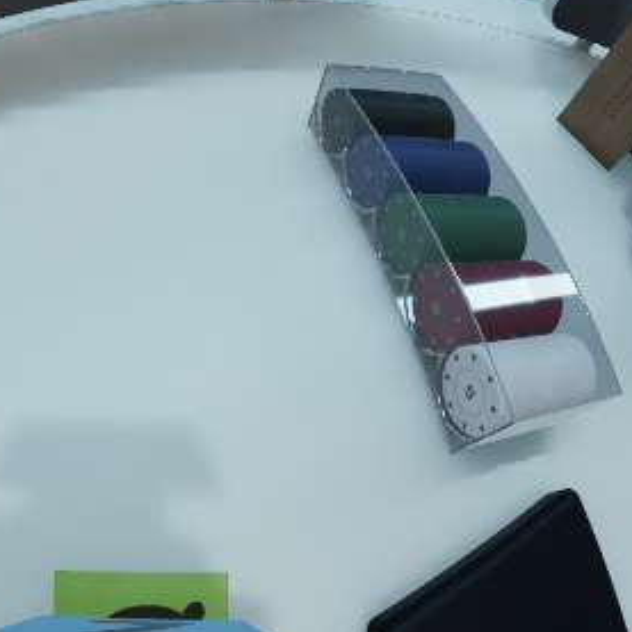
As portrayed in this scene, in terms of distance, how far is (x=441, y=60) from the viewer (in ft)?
1.323

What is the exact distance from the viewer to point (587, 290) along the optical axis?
0.314 meters

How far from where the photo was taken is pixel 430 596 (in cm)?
17.1

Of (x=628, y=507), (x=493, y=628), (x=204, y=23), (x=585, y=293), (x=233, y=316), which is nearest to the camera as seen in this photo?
(x=493, y=628)

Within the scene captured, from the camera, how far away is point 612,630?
0.186 m

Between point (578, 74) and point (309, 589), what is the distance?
0.594 metres

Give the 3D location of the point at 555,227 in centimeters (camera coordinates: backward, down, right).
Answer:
(-33.4, -7.0, 16.4)

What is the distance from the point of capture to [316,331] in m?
0.234

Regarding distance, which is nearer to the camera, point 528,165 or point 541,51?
point 528,165

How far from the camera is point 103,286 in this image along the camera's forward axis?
0.217 meters

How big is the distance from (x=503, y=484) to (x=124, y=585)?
179 mm

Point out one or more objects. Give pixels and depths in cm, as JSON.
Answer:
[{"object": "tall carton", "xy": [626, 117], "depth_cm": 36.6}]

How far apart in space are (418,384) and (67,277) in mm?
166

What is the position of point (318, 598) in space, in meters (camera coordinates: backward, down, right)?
(-0.178, 0.107, 0.004)

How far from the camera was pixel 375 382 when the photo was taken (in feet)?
0.757

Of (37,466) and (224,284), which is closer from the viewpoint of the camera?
(37,466)

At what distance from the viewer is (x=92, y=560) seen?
0.526 ft

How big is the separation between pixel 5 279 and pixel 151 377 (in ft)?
0.280
